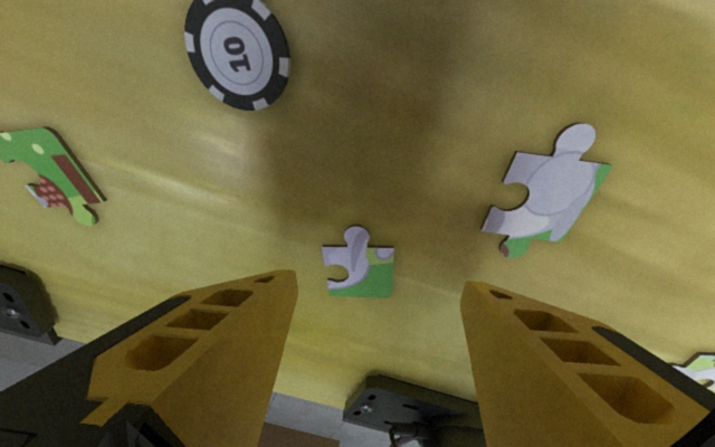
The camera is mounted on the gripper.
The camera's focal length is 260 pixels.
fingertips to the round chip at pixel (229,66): 10 cm
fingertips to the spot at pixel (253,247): 9 cm
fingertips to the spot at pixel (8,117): 19 cm
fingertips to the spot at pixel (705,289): 19 cm
